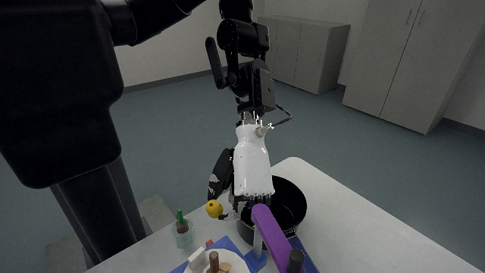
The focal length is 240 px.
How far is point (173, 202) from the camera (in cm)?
159.9
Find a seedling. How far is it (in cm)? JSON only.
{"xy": [184, 226], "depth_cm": 51.7}
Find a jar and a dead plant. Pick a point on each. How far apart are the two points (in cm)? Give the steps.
Jar: pixel (178, 241), depth ≈ 52.2 cm
Dead plant: pixel (226, 267), depth ≈ 34.0 cm
Difference in the image plane ≈ 12.6 cm
Depth difference = 52.2 - 34.0 = 18.2 cm
Straight-line distance = √(difference in the image plane² + depth difference²) = √(12.6² + 18.2²) = 22.1 cm
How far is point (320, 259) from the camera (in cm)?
52.1
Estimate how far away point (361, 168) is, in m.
1.932
